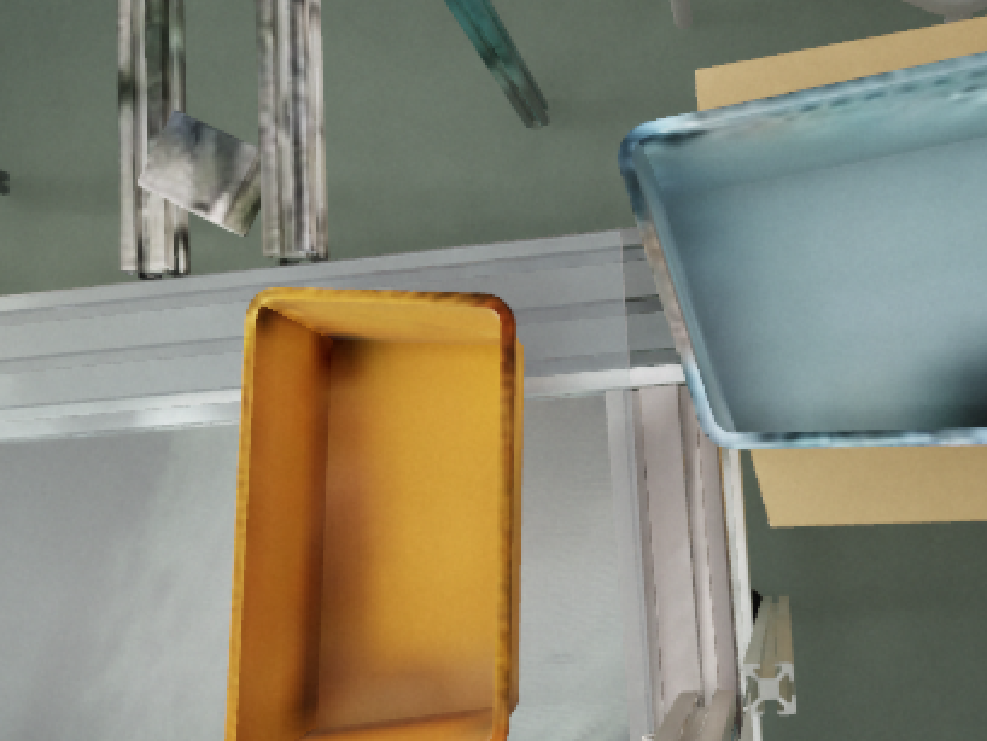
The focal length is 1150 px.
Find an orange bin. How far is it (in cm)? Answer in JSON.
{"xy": [322, 534], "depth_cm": 64.6}
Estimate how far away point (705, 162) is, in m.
0.55
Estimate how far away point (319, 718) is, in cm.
63.8
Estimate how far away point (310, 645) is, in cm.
63.2
